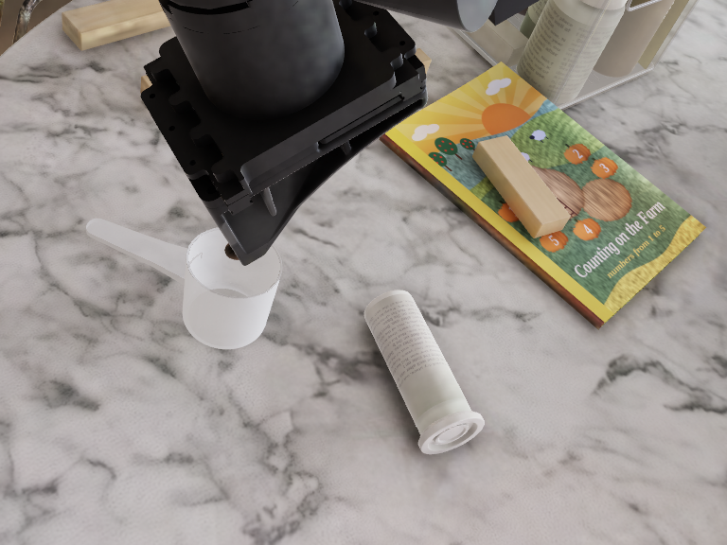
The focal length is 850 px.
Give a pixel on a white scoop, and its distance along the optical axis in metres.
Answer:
(208, 292), 0.409 metres

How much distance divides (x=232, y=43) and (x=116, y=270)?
21.5cm

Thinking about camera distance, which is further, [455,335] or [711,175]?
[711,175]

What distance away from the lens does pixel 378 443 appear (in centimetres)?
43.5

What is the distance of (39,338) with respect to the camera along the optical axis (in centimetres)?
42.5

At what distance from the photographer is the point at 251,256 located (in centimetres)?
40.2

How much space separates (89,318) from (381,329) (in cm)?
15.1

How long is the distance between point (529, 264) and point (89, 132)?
0.923 ft

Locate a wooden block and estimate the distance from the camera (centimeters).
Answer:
(535, 211), 53.2 centimeters

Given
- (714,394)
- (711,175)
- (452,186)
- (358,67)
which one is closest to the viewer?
(358,67)

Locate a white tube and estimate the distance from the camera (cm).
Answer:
[420, 376], 43.2 cm

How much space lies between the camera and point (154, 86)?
340 millimetres

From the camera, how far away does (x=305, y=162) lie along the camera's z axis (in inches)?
13.17

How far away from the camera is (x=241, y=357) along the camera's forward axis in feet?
1.465

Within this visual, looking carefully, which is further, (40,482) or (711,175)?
(711,175)

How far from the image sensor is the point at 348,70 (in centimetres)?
32.0

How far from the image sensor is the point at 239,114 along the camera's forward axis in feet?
1.036

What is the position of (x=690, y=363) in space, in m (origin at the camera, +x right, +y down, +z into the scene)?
(0.199, 0.056, 0.519)

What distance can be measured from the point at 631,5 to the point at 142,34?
353 millimetres

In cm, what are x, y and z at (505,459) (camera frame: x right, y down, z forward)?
(7.4, 9.8, 44.7)
